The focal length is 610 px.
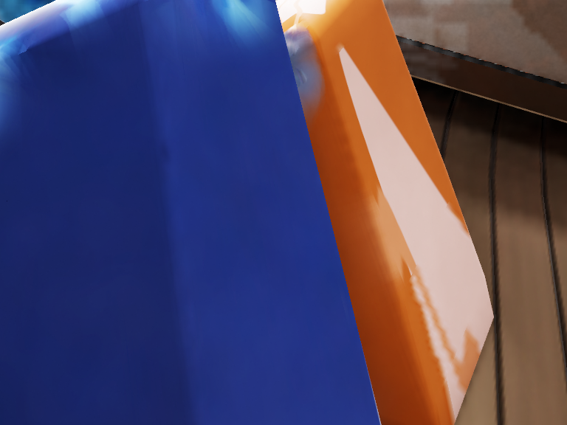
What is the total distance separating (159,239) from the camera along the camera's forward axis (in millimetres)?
353

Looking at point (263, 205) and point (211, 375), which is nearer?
point (211, 375)

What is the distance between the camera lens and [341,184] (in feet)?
1.58

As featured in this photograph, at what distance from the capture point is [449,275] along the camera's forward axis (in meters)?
0.54

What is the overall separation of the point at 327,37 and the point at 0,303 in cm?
31.1

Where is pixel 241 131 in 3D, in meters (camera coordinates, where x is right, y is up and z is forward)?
(-0.028, 0.053, 0.400)

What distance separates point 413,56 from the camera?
777mm

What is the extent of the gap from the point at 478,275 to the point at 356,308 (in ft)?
0.51

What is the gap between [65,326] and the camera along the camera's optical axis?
14.06 inches

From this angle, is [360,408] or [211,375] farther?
[360,408]

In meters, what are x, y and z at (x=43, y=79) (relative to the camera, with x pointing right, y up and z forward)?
(-0.151, 0.084, 0.388)

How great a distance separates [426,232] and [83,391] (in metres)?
0.31

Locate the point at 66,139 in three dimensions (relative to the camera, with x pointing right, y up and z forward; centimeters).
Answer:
(-13.3, 4.5, 37.8)

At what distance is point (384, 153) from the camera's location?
51.4cm

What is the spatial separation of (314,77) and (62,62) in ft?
0.63

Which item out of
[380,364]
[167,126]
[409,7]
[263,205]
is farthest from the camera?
[409,7]

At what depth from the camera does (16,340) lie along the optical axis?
0.36 m

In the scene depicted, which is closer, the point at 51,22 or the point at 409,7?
the point at 51,22

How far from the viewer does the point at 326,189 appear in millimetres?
486

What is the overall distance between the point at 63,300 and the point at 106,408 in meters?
0.07

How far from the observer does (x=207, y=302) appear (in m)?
0.35

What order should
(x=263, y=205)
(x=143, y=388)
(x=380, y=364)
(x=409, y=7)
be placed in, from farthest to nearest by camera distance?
(x=409, y=7) → (x=380, y=364) → (x=263, y=205) → (x=143, y=388)

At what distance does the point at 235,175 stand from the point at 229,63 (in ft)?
0.26
